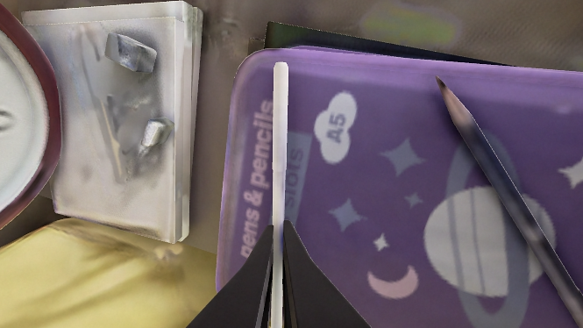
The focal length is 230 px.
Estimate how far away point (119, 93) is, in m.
0.204
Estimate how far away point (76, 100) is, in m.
0.216
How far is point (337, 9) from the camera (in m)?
0.182
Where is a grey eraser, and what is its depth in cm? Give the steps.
Pixel: (161, 131)
Opposite edges: (153, 146), (162, 117)
Size in the image = sqrt((162 - 153)**2 + (146 - 117)**2) = 30 px
Actual size ~ 2.5 cm
Distance from the camera = focal length * actual size / size in the image = 230 * 2.5 / 30 = 19.2 cm
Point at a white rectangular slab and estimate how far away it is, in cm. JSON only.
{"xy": [186, 16], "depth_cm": 19.2}
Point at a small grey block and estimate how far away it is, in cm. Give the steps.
Pixel: (133, 54)
Opposite edges: (123, 66), (136, 40)
Size in the image = sqrt((136 - 123)**2 + (66 - 40)**2) = 29 px
Actual size ~ 2.3 cm
Distance from the camera = focal length * actual size / size in the image = 230 * 2.3 / 29 = 18.2 cm
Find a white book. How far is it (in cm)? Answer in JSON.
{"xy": [194, 78], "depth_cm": 21.3}
